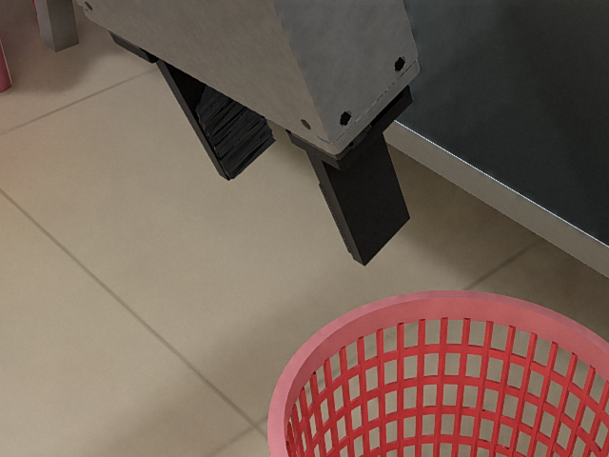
- Guess how far point (541, 126) is from the lens. Use inches.
- Looks like 40.1 in.
- Estimate depth: the red plastic basket located at (300, 368). Use inches.
- It's about 28.0 in away.
- How far away from the viewer does point (95, 130) sit (inches)?
- 55.5 in or so.
- Is point (225, 49) more in the foreground than point (203, 390)? Return a boolean.
- True
- Which one's nearer, point (583, 3) or point (16, 65)?
- The nearer one is point (583, 3).
